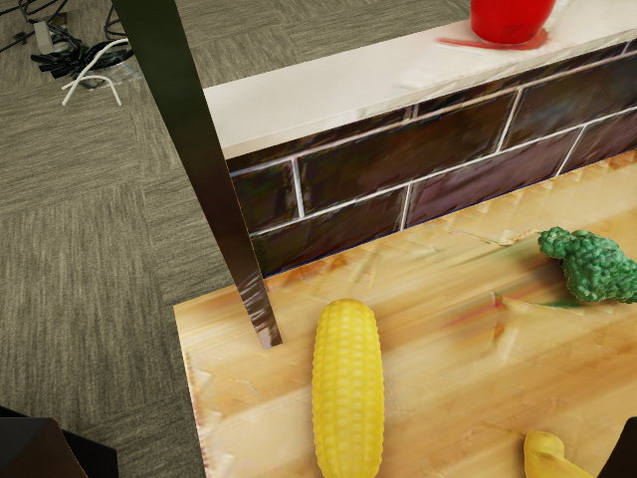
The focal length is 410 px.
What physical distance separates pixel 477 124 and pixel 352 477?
0.186 metres

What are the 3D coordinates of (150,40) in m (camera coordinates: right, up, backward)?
(-0.037, 0.043, -0.090)

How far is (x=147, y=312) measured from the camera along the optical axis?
88.3 centimetres

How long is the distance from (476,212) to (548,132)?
0.216ft

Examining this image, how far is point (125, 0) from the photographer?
83 millimetres

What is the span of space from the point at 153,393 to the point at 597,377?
75.9cm

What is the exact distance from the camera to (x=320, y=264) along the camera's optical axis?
271mm

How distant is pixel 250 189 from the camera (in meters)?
0.201

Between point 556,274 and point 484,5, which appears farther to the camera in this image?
point 556,274

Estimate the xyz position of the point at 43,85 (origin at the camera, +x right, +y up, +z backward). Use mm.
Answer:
(-933, 521, -1403)

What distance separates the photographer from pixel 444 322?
24.3cm

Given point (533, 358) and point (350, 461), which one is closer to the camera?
point (350, 461)

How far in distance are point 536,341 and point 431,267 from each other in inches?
2.82

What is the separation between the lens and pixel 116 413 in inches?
30.11

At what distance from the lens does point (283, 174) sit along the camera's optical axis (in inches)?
7.92

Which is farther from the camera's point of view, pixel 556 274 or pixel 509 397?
pixel 556 274

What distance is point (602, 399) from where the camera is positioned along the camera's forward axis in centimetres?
21.4
